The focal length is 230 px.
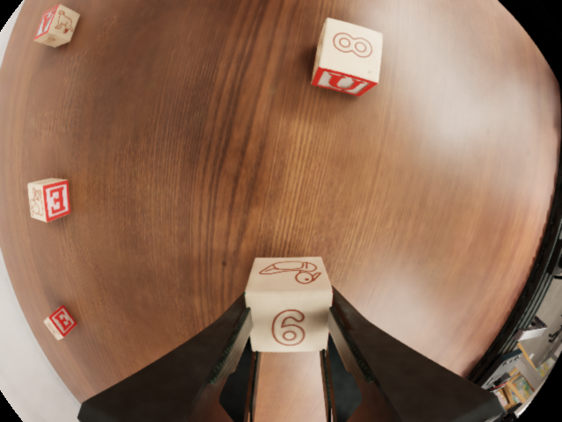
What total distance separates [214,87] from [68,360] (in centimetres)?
46.1

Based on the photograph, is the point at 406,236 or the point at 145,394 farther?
the point at 406,236

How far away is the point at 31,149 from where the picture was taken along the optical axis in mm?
125

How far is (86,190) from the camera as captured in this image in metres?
0.135

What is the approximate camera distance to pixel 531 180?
12.5 cm

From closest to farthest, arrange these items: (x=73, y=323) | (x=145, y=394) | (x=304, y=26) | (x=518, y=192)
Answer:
(x=145, y=394) → (x=304, y=26) → (x=518, y=192) → (x=73, y=323)

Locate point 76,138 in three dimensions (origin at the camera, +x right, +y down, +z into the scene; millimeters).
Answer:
(-162, -57, 124)

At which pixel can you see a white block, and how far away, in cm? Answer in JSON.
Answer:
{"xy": [283, 309], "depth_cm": 7.3}

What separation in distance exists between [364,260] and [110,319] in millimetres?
241

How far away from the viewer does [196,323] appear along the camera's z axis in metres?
0.161

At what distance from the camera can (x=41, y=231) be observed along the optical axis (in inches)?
5.75

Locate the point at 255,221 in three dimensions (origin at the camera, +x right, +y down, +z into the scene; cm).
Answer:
(-1.6, 0.7, 13.9)

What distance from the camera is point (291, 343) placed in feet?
0.251

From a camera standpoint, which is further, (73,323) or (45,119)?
(73,323)

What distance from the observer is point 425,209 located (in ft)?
0.443

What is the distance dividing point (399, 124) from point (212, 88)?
0.115m

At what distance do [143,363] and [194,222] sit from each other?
19.2 cm

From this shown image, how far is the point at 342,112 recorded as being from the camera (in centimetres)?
12.2
